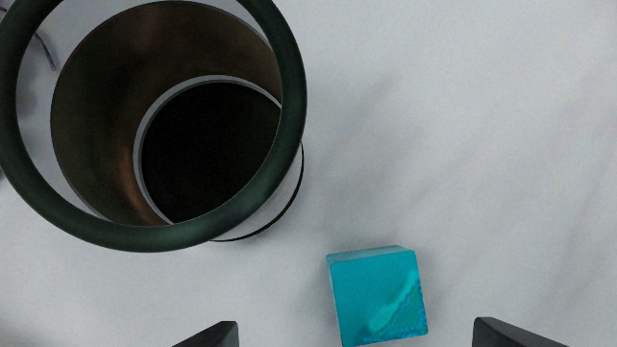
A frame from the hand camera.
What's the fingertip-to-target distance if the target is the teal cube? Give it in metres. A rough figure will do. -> 0.07
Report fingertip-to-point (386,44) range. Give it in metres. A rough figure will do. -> 0.17
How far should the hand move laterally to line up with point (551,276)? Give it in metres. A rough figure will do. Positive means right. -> 0.11
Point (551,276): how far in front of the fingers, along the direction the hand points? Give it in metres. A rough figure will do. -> 0.11
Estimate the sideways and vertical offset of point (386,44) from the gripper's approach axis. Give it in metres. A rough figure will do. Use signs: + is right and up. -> (0.03, 0.10)
